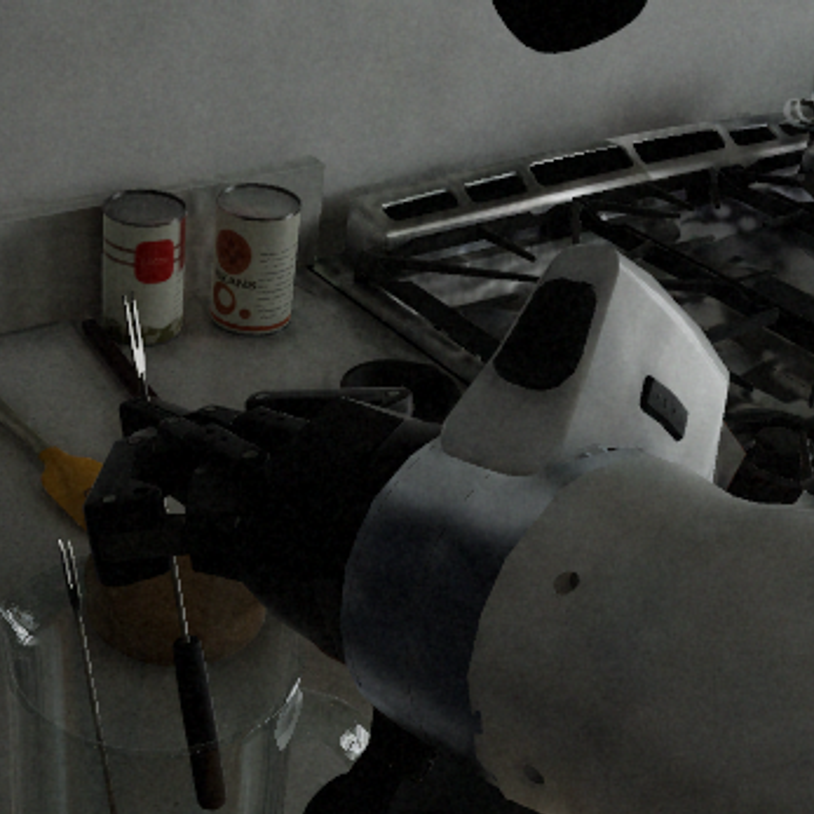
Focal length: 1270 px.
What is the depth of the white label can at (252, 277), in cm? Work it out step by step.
True span ≈ 13.4 cm
Edge pixels: (248, 337), (260, 183)
Span in pixels = √((260 - 248)² + (337 - 183)²) = 154 px
Distance = focal length × true span / span in pixels = 1270 × 13.4 / 154 = 110.5 cm
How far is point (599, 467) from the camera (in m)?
0.282
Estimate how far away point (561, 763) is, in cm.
26.0
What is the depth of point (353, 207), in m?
1.193
